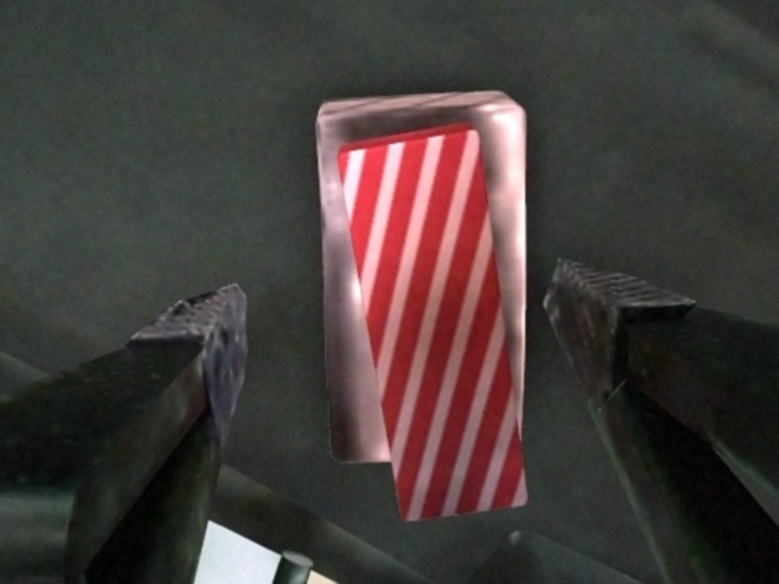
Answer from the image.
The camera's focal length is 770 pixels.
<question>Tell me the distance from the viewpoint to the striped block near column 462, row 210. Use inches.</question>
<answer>Roughly 5 in.</answer>
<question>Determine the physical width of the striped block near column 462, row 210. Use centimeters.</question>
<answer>Roughly 4 cm.</answer>
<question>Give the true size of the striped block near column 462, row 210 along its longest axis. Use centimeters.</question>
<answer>Roughly 8 cm.</answer>
